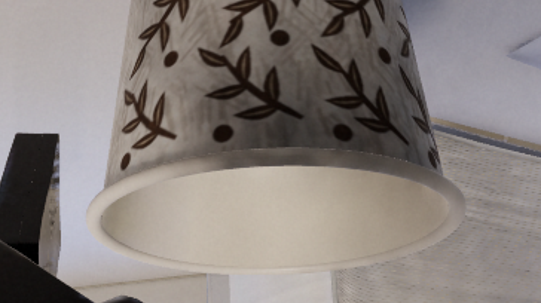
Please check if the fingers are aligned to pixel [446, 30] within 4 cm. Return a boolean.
false

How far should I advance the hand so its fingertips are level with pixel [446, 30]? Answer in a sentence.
Looking down the gripper's axis, the fingertips are behind pixel [446, 30] by 20.1 cm.

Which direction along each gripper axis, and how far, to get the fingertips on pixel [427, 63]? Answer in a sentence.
Using the gripper's own axes, the move from the fingertips to pixel [427, 63] is 9.5 cm to the right, 5.9 cm down and 22.0 cm forward.

